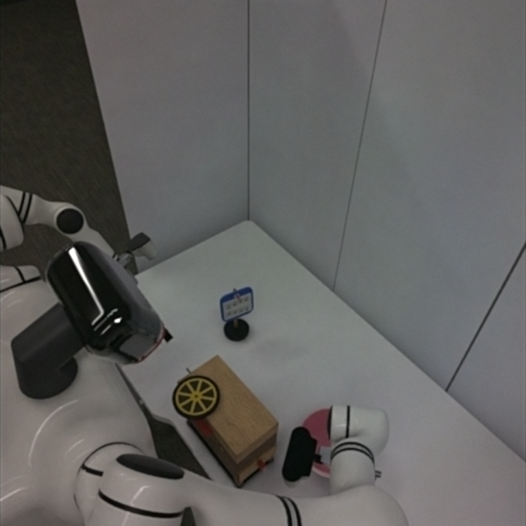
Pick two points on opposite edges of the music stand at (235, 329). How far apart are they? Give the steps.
Actual size ≈ 7.0 cm
Edge pixels: (224, 334), (249, 325)
Size in pixels = √((249 - 224)² + (334 - 325)²) = 27 px
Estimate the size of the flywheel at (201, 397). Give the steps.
Actual size ≈ 9.6 cm
Edge pixels: (172, 397), (220, 397)
Size in pixels = 220 - 172 = 48 px
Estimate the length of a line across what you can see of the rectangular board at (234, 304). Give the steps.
Actual size ≈ 8.9 cm
Edge pixels: (220, 310), (253, 298)
Size in pixels = √((253 - 220)² + (310 - 298)²) = 35 px
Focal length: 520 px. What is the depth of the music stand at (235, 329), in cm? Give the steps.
Depth = focal length × actual size / size in pixels = 520 × 7.0 / 27 = 134.8 cm
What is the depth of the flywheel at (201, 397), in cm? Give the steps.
Depth = focal length × actual size / size in pixels = 520 × 9.6 / 48 = 104.0 cm
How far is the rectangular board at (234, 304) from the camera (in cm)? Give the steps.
Depth = focal length × actual size / size in pixels = 520 × 8.9 / 35 = 132.2 cm
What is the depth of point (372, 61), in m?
1.017
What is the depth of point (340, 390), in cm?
127.6
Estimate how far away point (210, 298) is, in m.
1.470
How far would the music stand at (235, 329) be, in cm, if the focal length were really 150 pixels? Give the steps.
Depth = focal length × actual size / size in pixels = 150 × 7.0 / 27 = 38.9 cm
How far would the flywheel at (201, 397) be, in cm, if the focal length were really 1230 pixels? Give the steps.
Depth = focal length × actual size / size in pixels = 1230 × 9.6 / 48 = 246.0 cm
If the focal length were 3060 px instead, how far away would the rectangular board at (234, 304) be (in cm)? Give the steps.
Depth = focal length × actual size / size in pixels = 3060 × 8.9 / 35 = 778.1 cm
